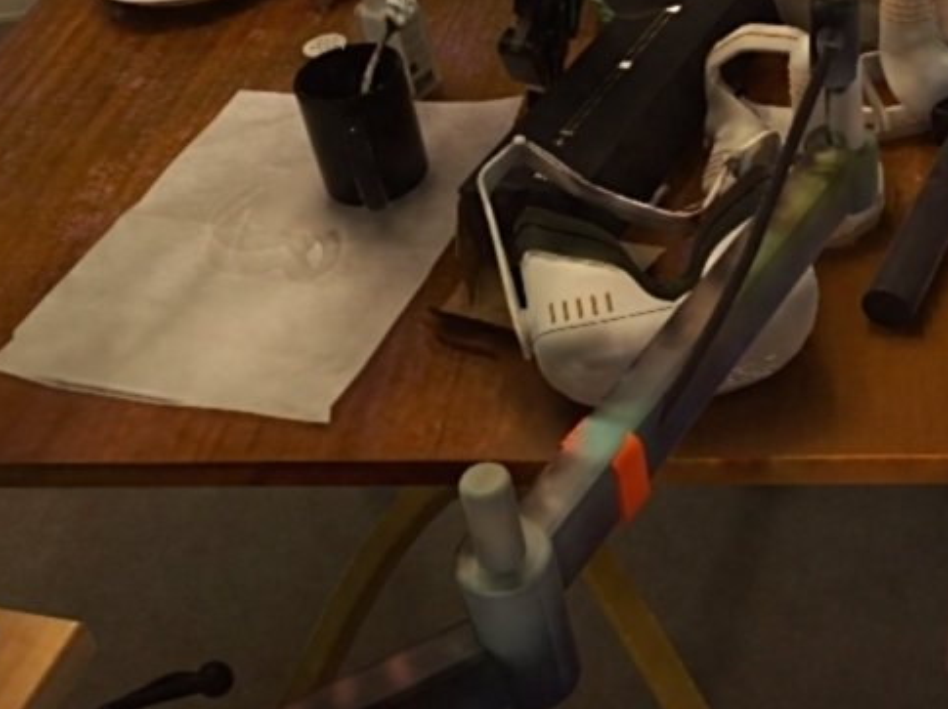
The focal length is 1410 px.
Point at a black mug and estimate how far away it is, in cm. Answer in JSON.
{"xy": [344, 143], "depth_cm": 101.9}
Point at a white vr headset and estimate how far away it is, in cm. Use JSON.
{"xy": [591, 309], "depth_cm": 79.1}
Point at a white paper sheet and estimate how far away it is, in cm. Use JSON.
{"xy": [264, 258], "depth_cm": 102.7}
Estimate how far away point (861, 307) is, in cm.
88.8
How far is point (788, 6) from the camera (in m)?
1.096
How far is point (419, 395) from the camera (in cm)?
88.6
